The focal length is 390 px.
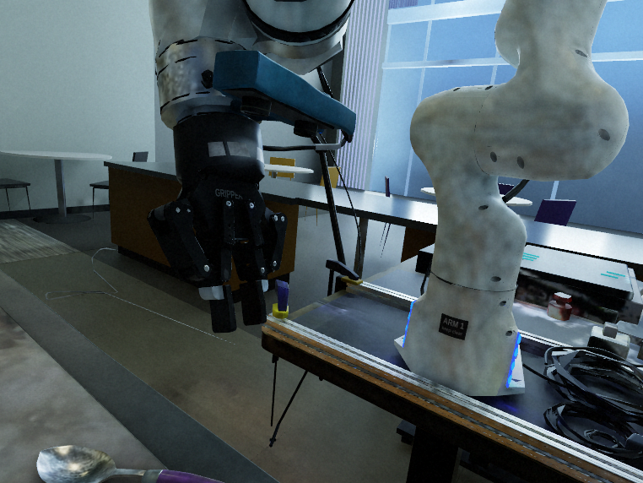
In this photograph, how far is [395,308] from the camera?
79.6 cm

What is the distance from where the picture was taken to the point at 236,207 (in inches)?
12.98

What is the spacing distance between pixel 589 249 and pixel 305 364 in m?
1.375

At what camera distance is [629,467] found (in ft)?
1.284

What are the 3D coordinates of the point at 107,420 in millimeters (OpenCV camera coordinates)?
(-174, 145, 315)

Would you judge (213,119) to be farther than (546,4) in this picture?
No

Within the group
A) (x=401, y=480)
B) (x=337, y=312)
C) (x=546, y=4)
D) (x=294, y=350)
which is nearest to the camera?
(x=546, y=4)

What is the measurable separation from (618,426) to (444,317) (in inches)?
9.36

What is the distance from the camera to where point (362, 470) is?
4.471ft

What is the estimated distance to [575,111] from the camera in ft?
1.234

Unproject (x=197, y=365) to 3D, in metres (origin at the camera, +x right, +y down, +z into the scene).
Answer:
(-0.602, 0.602, 1.893)

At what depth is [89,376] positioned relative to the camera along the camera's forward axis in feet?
1.232

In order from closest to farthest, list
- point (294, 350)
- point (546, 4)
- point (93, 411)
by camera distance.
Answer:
1. point (93, 411)
2. point (546, 4)
3. point (294, 350)

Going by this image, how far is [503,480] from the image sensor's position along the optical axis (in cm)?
127.3

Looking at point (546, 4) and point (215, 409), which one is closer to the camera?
point (546, 4)

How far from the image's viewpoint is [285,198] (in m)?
2.135

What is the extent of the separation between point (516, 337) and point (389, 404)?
18.8 centimetres

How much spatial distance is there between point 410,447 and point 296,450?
437 mm

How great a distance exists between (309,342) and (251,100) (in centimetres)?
41.3

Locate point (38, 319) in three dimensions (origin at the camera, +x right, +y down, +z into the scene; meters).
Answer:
(-0.344, 0.095, 0.472)

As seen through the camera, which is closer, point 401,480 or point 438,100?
point 438,100

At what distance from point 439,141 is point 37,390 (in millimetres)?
499

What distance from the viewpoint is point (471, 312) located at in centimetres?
48.8
